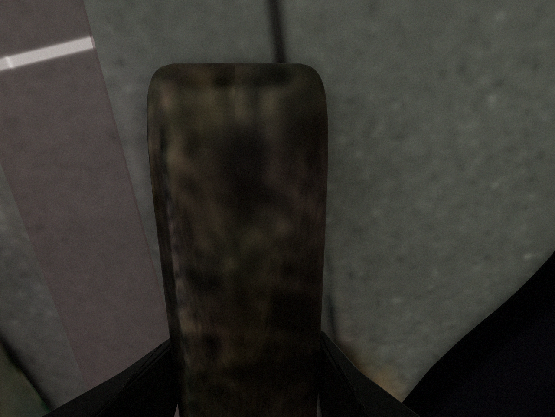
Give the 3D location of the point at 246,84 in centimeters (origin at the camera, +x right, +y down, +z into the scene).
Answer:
(-0.8, -3.1, 7.6)

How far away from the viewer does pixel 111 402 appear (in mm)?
67

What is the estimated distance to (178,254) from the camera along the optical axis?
87mm

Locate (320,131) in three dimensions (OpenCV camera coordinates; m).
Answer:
(0.011, -0.020, 0.078)

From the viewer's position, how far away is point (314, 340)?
96 mm

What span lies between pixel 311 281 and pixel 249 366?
0.037m

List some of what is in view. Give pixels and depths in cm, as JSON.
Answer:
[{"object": "mottled rectangular block", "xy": [251, 119], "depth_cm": 7.7}]

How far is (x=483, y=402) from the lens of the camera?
14.0 centimetres

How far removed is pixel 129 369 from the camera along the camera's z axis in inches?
3.26

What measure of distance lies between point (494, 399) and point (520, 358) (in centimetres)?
2.4

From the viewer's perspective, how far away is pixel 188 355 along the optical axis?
0.097m

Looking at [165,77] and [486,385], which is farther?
[486,385]

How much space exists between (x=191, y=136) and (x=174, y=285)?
0.146 feet

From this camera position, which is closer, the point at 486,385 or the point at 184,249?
the point at 184,249

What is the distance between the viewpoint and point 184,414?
0.105 m

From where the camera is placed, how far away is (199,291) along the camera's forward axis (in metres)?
0.090

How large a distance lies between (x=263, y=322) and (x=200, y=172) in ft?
0.164
